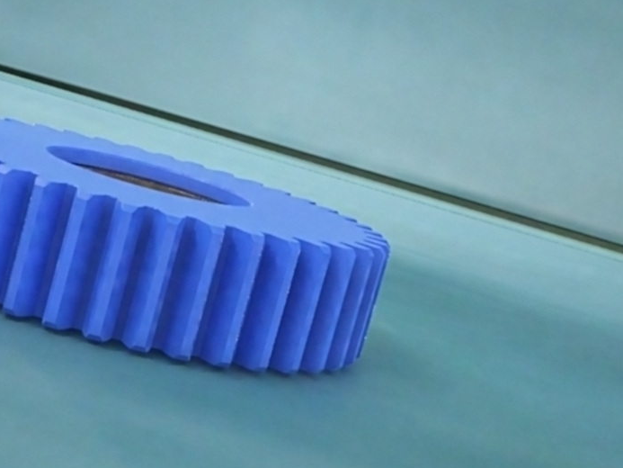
3D distance between the large blue gear at (13, 205) and pixel (239, 142) (cm):
41
pixel (314, 237) depth (from camera) (cm):
23
farther item, pixel (538, 208) vs pixel (3, 174):
pixel (538, 208)
farther from viewpoint the large blue gear at (13, 205) vs pixel (229, 9):
pixel (229, 9)
distance from camera to pixel (330, 86) (cm):
63
depth order pixel (389, 218) vs pixel (239, 142) - farther:
pixel (239, 142)
